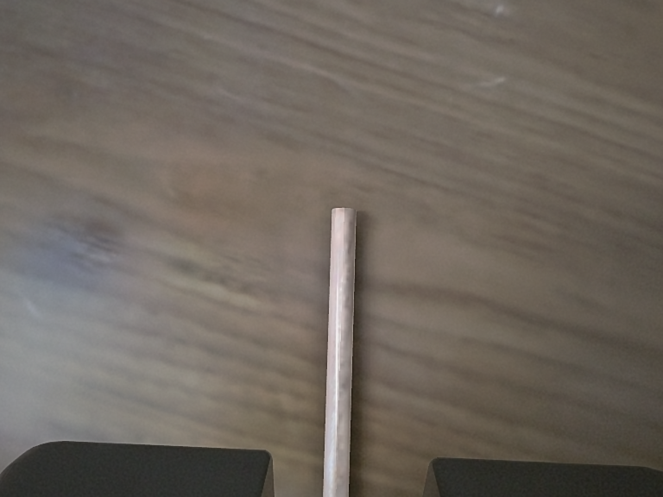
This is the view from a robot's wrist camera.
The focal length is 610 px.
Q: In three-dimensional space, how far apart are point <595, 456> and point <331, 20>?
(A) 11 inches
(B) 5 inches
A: (B) 5 inches
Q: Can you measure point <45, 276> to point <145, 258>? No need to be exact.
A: 1 inch
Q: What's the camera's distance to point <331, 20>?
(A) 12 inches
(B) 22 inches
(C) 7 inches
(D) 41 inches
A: (C) 7 inches
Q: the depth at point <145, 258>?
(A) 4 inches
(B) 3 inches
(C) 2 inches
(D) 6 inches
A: (D) 6 inches
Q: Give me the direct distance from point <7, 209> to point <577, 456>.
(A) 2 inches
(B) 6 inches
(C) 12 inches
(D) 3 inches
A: (B) 6 inches
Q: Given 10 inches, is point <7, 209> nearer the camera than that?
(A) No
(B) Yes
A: (B) Yes
